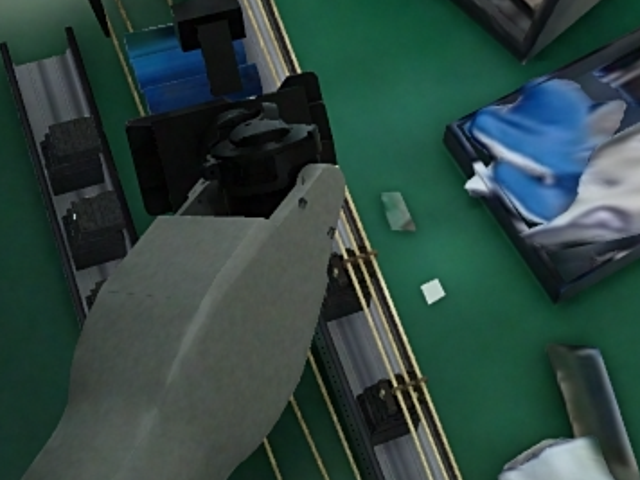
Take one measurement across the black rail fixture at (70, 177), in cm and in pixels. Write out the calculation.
Actual span ≈ 5.7 cm
Opposite edges: (39, 187), (114, 165)
Span in pixels = √((114 - 39)² + (187 - 165)²) = 78 px
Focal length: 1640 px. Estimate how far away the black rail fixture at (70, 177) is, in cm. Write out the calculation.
Distance = focal length × actual span / span in pixels = 1640 × 5.7 / 78 = 119.8 cm
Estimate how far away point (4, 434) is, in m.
1.184
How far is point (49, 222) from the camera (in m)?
1.268
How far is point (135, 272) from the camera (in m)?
0.912
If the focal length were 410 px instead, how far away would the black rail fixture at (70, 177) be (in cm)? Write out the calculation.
Distance = focal length × actual span / span in pixels = 410 × 5.7 / 78 = 30.0 cm
